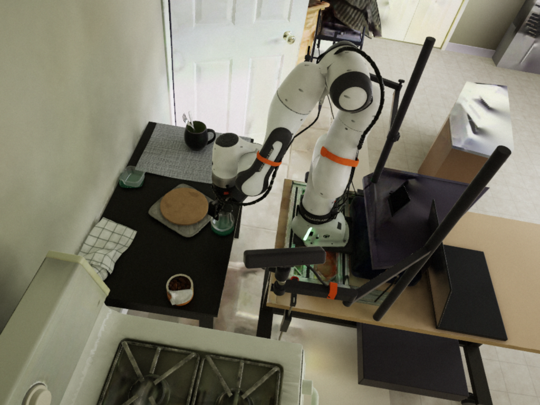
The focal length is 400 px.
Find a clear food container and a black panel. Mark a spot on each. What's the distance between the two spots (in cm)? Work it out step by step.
Clear food container: pixel (135, 177), depth ≈ 162.6 cm
Black panel: pixel (457, 309), depth ≈ 141.8 cm
Gap across the image ≈ 131.3 cm
Depth gap = 162.6 − 141.8 = 20.8 cm
Distance = √(gap across the image² + depth gap²) = √(131.3² + 20.8²) = 132.9 cm
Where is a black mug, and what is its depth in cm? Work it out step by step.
Position in the image: (201, 140)
Edges: (185, 143), (206, 128)
Apparent size = √((206 − 185)² + (143 − 128)²) = 26 px
Real size ≈ 11.7 cm
Depth = focal length × real size / apparent size = 400 × 11.7 / 26 = 180.0 cm
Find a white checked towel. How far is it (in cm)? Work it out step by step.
Position in the image: (112, 241)
Edges: (88, 235), (120, 256)
Apparent size = √((120 − 88)² + (256 − 235)²) = 38 px
Real size ≈ 13.9 cm
Depth = focal length × real size / apparent size = 400 × 13.9 / 38 = 146.3 cm
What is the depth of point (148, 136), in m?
1.81
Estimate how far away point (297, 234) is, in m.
1.50
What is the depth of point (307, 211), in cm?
140.0
